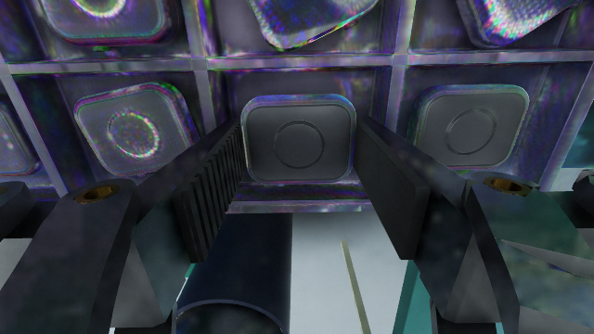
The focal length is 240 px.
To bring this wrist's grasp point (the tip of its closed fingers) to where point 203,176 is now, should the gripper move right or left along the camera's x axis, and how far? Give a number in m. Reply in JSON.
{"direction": "left", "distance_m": 0.024}

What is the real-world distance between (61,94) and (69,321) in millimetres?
136

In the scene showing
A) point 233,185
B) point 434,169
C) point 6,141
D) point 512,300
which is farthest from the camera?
point 6,141

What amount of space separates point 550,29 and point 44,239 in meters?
0.168

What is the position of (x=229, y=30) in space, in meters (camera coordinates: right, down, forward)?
(-0.028, -0.057, 0.101)

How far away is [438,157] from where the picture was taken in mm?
113

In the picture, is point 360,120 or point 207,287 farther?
point 207,287

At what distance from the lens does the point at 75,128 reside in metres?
0.118

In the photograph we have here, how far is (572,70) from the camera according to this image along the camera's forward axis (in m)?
0.098

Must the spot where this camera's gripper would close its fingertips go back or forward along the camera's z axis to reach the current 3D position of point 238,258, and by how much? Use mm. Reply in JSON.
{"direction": "forward", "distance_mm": 261}

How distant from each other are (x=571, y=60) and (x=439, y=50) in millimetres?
45

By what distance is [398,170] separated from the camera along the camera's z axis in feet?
0.190

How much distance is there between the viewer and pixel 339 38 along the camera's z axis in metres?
0.102

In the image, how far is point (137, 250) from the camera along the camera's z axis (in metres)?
0.039

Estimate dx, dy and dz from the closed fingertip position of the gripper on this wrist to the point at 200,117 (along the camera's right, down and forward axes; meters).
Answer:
(-0.048, -0.011, 0.003)

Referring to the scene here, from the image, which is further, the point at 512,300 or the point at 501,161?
the point at 501,161

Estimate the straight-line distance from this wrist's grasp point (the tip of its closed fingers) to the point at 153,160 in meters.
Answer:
0.069

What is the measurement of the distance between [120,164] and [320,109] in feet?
0.320

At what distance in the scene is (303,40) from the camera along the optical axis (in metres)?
0.092

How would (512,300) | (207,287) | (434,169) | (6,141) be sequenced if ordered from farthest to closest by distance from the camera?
(207,287), (6,141), (434,169), (512,300)

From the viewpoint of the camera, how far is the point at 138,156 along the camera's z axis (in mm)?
112

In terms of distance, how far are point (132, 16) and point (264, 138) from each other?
0.066 metres

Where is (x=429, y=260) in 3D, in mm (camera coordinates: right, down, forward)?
(28, 20, 51)

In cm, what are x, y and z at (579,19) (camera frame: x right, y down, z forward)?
(11.1, -5.8, 9.5)

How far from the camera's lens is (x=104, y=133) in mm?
108

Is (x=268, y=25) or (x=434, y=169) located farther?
(x=268, y=25)

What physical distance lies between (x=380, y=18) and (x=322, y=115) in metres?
0.047
